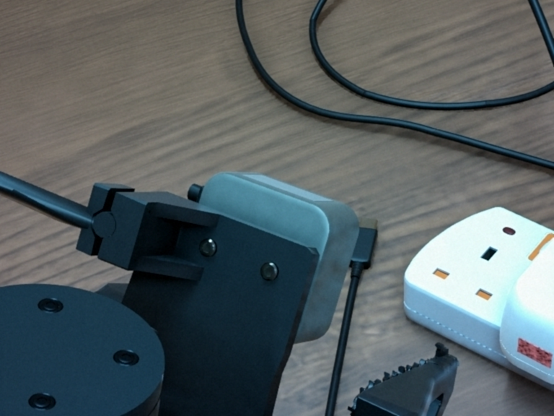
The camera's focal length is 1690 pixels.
Query: Depth of the black charger cable located at (520, 157) from the viewer?
Result: about 82.6 cm
Query: Depth of the spot at pixel (258, 129) from the viewer?
Result: about 86.0 cm
Query: Depth of the spot at pixel (397, 100) from the viewer?
Result: about 86.4 cm
